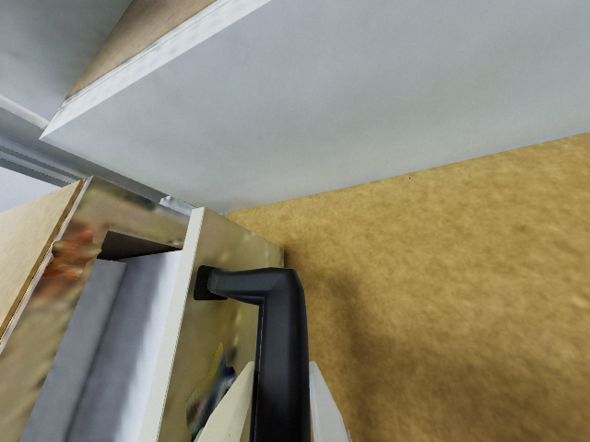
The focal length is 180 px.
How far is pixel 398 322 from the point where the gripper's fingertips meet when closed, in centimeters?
16.6

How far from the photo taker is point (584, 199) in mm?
202

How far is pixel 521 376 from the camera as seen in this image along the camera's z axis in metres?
0.175

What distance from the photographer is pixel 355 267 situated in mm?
263

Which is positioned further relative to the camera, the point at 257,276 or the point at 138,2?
the point at 138,2

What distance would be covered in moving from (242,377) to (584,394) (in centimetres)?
29.5

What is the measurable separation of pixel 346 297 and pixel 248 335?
0.137 m

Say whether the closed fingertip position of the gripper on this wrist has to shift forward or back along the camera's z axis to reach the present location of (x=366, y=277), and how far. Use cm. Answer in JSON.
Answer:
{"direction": "forward", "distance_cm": 12.2}

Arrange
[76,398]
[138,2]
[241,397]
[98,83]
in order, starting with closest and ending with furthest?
[241,397]
[98,83]
[76,398]
[138,2]

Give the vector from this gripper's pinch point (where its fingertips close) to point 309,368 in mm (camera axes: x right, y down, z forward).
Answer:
(19, -8, -6)

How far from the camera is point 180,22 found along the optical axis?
153 millimetres

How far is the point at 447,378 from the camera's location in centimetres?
19.2

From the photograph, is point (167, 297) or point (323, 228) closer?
point (167, 297)

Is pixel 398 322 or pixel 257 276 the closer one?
pixel 257 276

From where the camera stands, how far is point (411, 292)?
229 mm

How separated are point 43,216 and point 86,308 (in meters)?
0.127

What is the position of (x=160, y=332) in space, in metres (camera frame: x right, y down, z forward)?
(-0.161, 0.135, 0.218)

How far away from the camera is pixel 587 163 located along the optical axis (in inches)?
8.32

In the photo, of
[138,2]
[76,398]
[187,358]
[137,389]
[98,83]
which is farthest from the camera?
[138,2]

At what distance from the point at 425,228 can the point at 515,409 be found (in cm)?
18.6

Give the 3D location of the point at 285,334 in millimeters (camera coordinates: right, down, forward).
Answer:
(-6, 72, 115)

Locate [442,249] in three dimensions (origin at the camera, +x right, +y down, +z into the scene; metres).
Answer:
(0.191, 0.036, 0.233)

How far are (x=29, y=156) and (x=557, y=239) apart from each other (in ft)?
1.947

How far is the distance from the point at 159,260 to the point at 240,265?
0.515 feet

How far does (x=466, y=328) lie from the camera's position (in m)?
0.200

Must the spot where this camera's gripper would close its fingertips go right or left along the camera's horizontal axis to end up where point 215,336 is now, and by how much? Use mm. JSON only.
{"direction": "left", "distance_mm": 58}

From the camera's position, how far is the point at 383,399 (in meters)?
0.204
